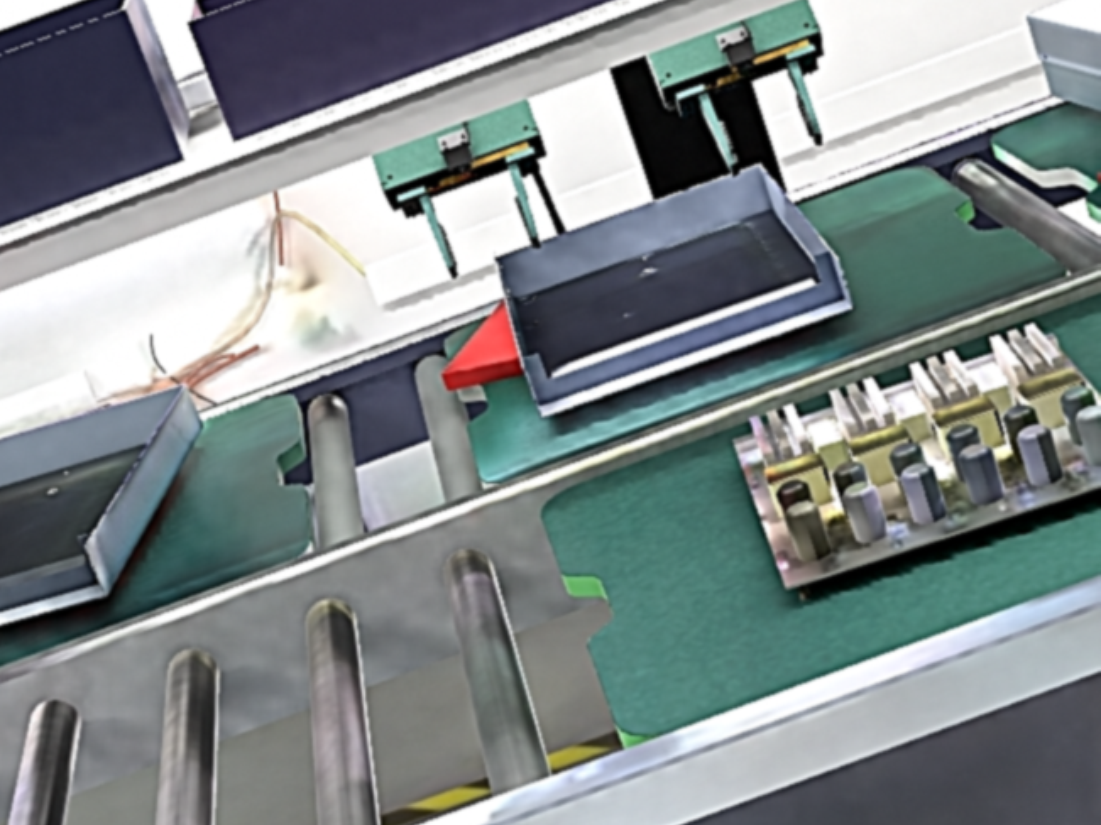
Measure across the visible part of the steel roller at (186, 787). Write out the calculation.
True size ≈ 3.8 cm
Edge pixels: (159, 785), (214, 790)
Size in the image = √((214 - 159)² + (790 - 785)²) = 55 px
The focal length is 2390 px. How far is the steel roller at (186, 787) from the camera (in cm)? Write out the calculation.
Depth = focal length · true size / size in the image = 2390 · 3.8 / 55 = 165.1 cm
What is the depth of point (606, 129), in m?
3.761
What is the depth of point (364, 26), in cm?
162.3
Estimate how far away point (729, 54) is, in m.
2.099
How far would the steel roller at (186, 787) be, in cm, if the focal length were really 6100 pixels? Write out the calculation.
Depth = focal length · true size / size in the image = 6100 · 3.8 / 55 = 421.5 cm
